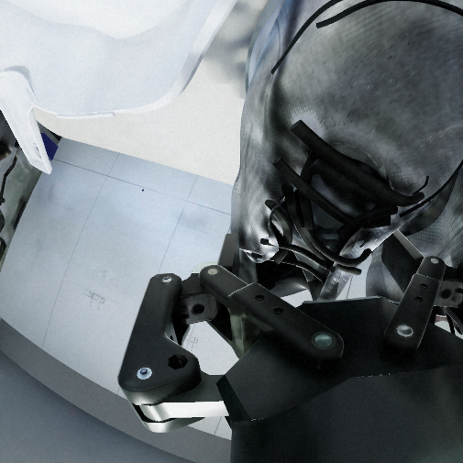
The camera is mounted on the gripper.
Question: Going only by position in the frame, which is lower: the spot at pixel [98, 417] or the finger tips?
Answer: In the frame, the spot at pixel [98, 417] appears lower than the finger tips.

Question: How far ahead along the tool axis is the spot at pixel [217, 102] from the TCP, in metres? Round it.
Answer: Around 0.05 m to go.

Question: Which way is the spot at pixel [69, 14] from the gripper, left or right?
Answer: Looks like left.

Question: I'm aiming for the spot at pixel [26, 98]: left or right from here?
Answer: It's left for the spot at pixel [26, 98].

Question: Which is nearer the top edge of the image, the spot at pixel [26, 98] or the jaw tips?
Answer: The spot at pixel [26, 98] is closer to the top edge than the jaw tips.

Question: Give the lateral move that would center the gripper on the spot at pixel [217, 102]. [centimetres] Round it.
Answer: About 6 cm to the left.

